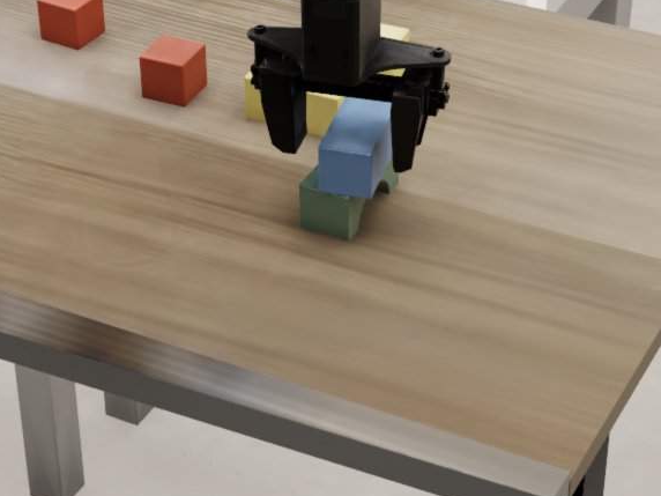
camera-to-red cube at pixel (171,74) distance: 108.0 cm
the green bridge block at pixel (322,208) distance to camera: 97.3 cm
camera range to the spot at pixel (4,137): 106.5 cm
